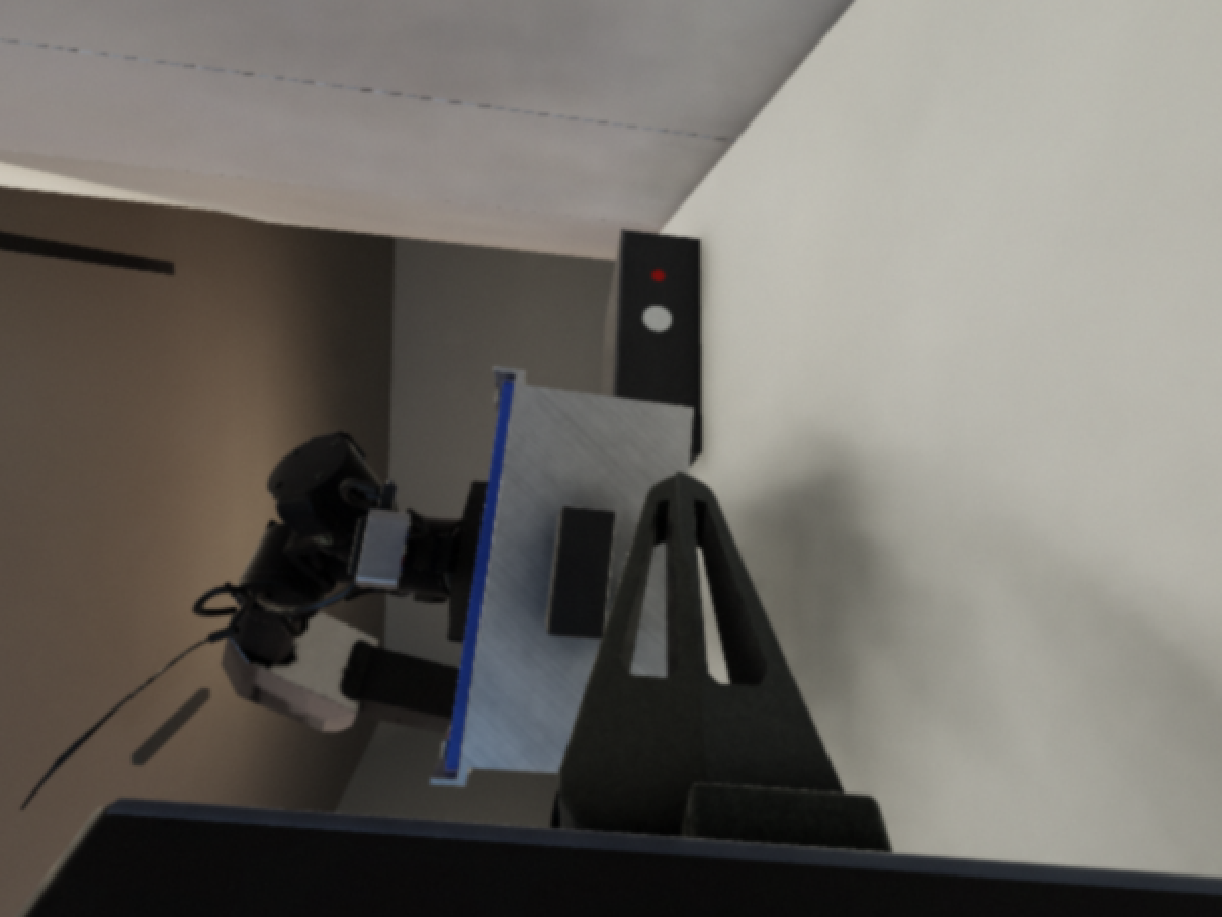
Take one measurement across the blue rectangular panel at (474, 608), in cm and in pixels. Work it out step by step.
Real size ≈ 12.4 cm
Endpoints: (451, 771), (508, 378)
Size in the image = √((508 − 451)² + (771 − 378)²) = 397 px
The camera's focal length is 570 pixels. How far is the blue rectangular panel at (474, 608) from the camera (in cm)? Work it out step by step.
Depth = focal length × real size ÷ size in the image = 570 × 12.4 ÷ 397 = 17.8 cm
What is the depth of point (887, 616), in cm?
19.6
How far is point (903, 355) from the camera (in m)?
0.20
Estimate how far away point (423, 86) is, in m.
0.42
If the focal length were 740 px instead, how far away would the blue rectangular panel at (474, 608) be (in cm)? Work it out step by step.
Depth = focal length × real size ÷ size in the image = 740 × 12.4 ÷ 397 = 23.1 cm
